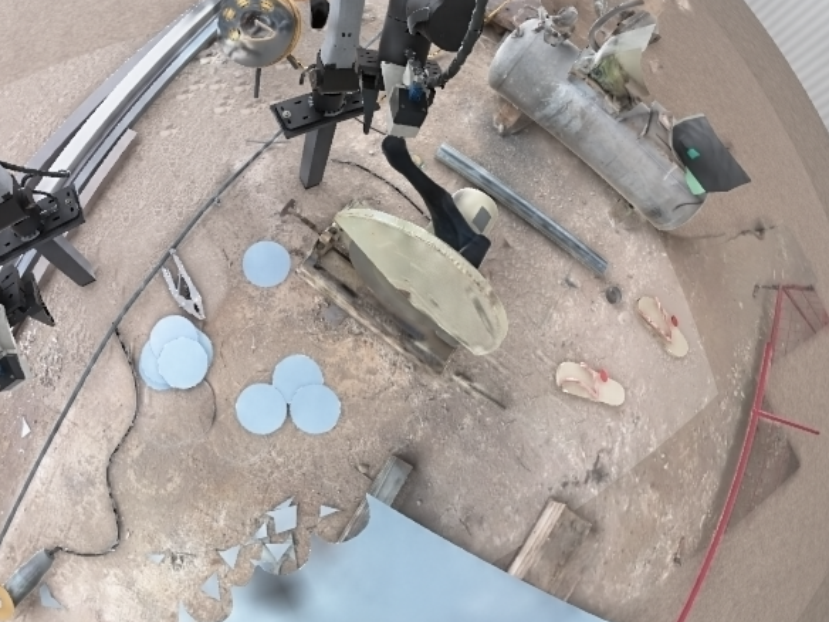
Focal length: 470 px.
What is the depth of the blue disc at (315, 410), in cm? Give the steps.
Real span ≈ 11.8 cm
Edge pixels: (315, 383), (315, 434)
Span in the image = 434 - 383 = 51 px
Distance from the camera = focal length · real span / span in the image = 470 · 11.8 / 51 = 108.7 cm
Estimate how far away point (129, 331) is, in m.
1.017
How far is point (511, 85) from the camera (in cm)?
121.0
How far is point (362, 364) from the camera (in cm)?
111.8
